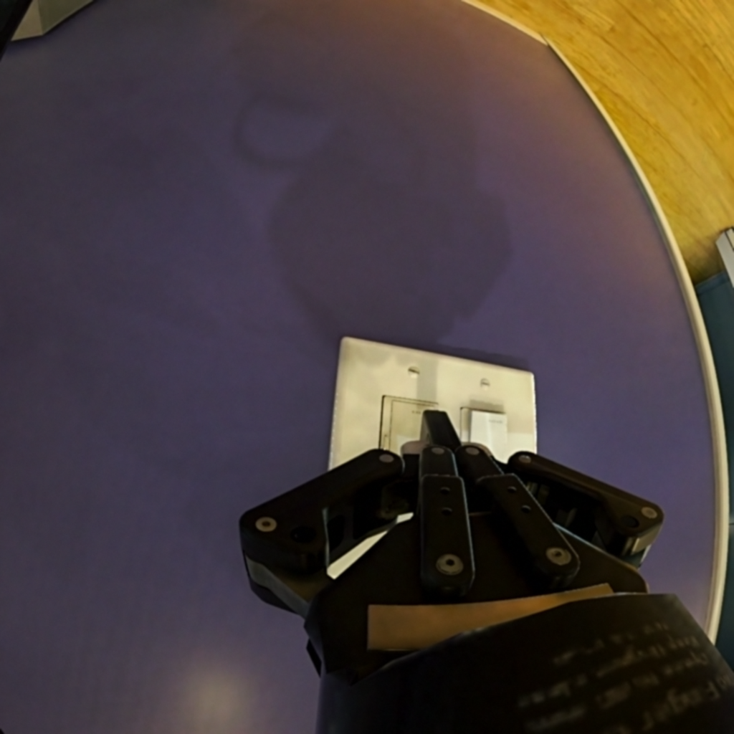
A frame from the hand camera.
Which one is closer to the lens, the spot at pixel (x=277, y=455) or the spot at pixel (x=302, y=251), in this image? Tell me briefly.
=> The spot at pixel (x=277, y=455) is closer to the camera.
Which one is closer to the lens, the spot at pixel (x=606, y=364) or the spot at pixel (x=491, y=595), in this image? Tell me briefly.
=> The spot at pixel (x=491, y=595) is closer to the camera.
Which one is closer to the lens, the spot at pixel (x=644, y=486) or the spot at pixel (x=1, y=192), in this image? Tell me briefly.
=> The spot at pixel (x=1, y=192) is closer to the camera.
